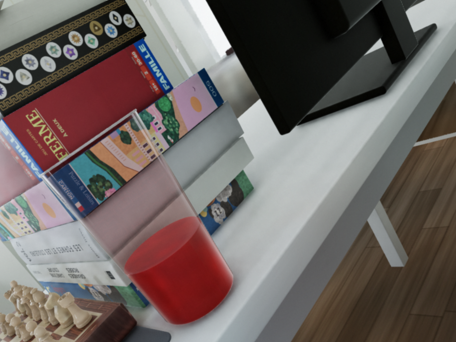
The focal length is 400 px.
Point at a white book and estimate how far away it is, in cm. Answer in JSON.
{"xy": [187, 163], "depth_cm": 45.9}
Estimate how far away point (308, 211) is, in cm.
38.2
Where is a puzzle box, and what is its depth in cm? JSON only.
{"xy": [162, 122], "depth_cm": 44.1}
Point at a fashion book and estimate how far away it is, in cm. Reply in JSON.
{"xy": [208, 185], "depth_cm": 46.7}
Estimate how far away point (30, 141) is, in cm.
37.0
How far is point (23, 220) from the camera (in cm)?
50.1
